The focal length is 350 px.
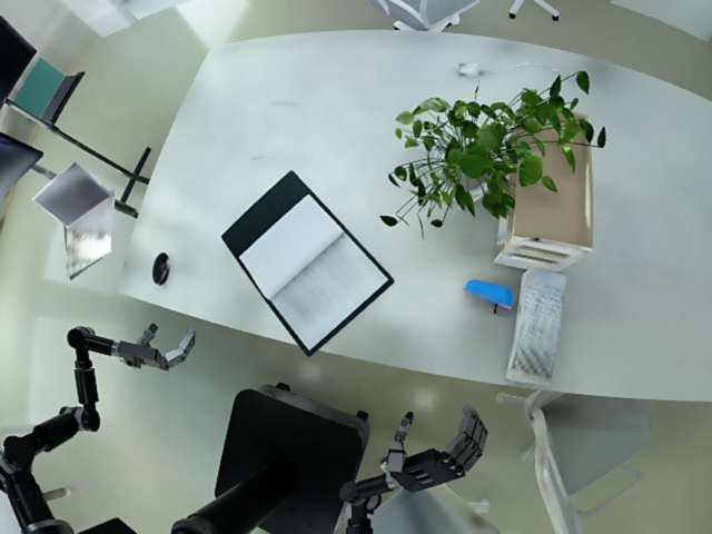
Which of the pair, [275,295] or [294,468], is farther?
[294,468]

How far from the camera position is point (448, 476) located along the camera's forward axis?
685mm

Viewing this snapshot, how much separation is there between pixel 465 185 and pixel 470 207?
132 millimetres

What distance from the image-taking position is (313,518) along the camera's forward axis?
1.17 m

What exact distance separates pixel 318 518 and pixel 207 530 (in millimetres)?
637

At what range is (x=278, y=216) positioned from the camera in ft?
3.50

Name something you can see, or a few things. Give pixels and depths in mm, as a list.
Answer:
- black computer mouse [164, 267]: 1099 mm
- laptop [77, 214]: 1126 mm
- open document [276, 247]: 1042 mm
- potted plant [474, 166]: 683 mm
- blue tissue pack [503, 296]: 815 mm
- white rectangular box [527, 334]: 790 mm

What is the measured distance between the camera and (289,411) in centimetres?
128.5

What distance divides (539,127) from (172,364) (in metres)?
1.12

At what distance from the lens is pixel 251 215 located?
1.09 metres

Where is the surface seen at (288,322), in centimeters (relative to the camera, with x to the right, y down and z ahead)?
(-19.4, 15.9, 99.0)

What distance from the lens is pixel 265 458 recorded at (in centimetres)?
126.4

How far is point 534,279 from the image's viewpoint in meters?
0.81

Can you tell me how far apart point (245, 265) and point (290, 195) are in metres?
0.26

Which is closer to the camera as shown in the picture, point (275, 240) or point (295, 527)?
point (275, 240)

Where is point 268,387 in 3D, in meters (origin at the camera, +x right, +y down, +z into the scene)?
(-0.397, 0.549, 1.499)

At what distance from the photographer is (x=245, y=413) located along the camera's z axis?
1320mm

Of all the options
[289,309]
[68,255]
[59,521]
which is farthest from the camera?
[68,255]
